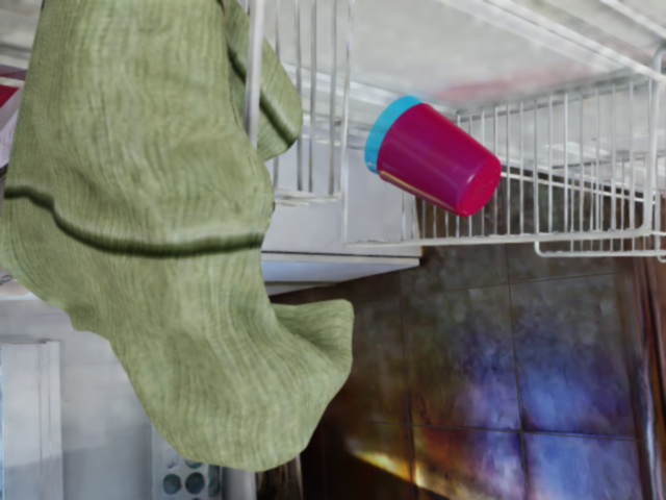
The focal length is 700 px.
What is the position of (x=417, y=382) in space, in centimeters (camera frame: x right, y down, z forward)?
(19.9, 31.1, 163.8)

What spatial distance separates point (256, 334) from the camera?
0.232 metres

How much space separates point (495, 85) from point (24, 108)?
0.369 m

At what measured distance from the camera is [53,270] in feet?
1.022

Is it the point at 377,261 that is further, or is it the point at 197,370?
the point at 377,261

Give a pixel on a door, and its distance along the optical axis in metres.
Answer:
(480, 67), 0.505 metres

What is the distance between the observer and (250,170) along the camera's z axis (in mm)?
213

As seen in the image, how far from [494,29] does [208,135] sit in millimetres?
276

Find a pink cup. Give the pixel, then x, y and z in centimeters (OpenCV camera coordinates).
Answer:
(443, 177), at (8.9, -5.8, 56.0)

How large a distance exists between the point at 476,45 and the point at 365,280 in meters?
1.338

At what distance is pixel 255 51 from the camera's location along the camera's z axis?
0.751 ft

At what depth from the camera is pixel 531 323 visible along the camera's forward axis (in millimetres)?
1429

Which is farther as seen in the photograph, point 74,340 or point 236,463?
point 74,340

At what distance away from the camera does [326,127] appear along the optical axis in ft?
2.307

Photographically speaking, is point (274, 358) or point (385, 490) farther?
point (385, 490)

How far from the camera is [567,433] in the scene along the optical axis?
135.9 centimetres

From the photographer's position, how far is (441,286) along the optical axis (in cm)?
160.0

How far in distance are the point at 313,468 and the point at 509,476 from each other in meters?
0.616

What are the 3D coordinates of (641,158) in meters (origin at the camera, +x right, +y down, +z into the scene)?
(0.367, -0.108, 0.831)
